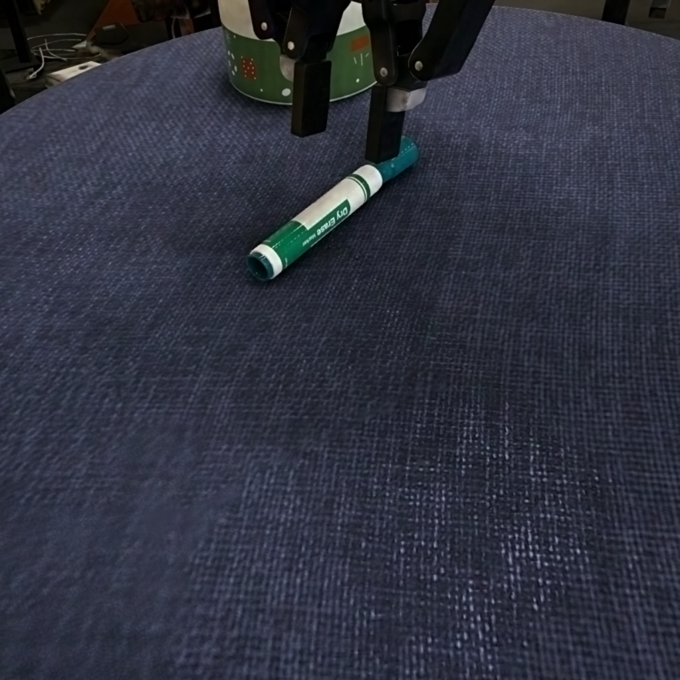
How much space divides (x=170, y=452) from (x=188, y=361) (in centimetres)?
5.0

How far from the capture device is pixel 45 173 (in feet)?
1.48

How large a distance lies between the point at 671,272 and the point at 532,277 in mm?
67

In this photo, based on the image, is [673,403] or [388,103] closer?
[673,403]

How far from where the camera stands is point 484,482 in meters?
0.27

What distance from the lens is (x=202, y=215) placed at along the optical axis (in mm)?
408

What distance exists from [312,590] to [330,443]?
0.06 meters

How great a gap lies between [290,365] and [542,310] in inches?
4.77

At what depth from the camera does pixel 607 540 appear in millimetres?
252

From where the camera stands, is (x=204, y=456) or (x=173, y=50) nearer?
(x=204, y=456)

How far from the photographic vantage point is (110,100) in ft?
1.69

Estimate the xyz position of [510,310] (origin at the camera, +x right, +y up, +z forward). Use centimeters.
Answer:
(8.1, 1.4, 33.6)

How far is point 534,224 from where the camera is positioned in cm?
38.1

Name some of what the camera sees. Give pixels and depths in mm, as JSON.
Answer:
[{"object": "marker", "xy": [332, 213], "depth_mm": 378}]

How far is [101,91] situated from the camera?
52.7 centimetres

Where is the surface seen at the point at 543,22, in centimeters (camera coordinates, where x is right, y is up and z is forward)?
(16.1, 25.1, 56.2)

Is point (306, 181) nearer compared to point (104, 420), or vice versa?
point (104, 420)

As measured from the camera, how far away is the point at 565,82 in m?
0.49
